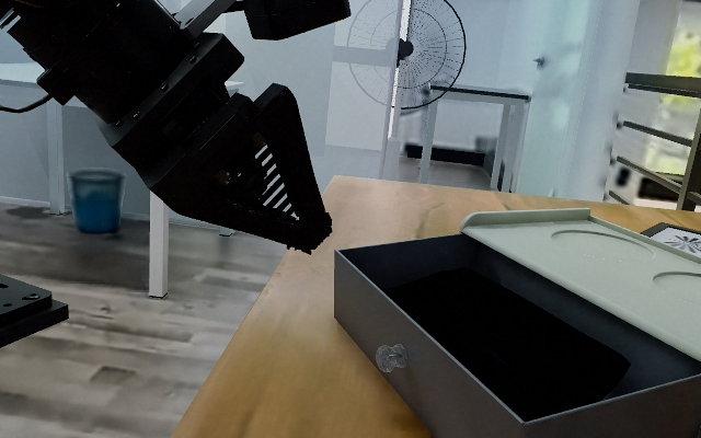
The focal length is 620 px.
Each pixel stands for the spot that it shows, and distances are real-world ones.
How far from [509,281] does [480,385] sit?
20.3 centimetres

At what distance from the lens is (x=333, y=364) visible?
0.434m

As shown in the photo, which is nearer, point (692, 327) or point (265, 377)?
point (692, 327)

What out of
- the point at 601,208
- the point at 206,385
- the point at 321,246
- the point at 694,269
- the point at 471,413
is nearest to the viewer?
the point at 471,413

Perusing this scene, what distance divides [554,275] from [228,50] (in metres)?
0.282

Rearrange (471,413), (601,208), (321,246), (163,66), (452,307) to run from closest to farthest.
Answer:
(163,66), (471,413), (452,307), (321,246), (601,208)

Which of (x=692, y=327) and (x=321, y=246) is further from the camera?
(x=321, y=246)

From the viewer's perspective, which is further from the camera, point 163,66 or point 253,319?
point 253,319

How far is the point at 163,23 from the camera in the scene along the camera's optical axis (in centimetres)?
26.9

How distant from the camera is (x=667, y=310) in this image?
0.382m

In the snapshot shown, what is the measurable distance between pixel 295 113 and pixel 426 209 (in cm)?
62.6

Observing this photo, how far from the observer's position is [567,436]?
294 mm

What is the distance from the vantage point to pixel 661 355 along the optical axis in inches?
14.48

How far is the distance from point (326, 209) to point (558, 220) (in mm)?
338

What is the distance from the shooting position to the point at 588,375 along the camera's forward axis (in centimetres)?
35.1

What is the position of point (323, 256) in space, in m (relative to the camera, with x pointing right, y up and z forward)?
(-0.028, -0.039, 0.645)

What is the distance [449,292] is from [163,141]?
0.259m

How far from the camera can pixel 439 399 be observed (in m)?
0.350

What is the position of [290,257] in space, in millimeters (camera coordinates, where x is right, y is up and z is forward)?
(-61, -40, 634)

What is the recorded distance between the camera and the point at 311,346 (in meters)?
0.456

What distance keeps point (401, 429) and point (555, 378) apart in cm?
9.4

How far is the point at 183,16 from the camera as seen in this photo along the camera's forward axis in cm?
29.0

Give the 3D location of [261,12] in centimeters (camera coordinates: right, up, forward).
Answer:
(-4.1, 9.5, 28.5)
